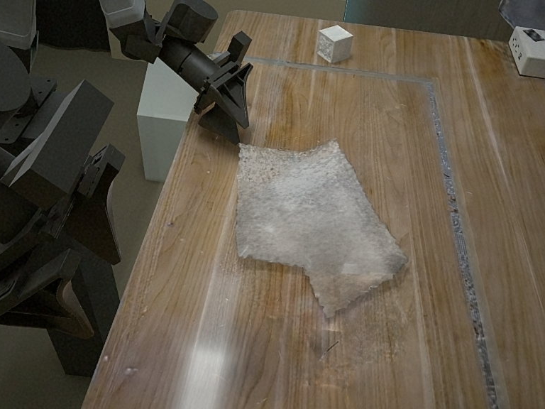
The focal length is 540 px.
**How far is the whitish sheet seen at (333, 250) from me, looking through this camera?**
approximately 77.1 centimetres

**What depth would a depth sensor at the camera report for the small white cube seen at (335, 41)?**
approximately 112.3 centimetres

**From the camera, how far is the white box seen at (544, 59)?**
approximately 114.1 centimetres

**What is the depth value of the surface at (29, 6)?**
approximately 82.9 centimetres

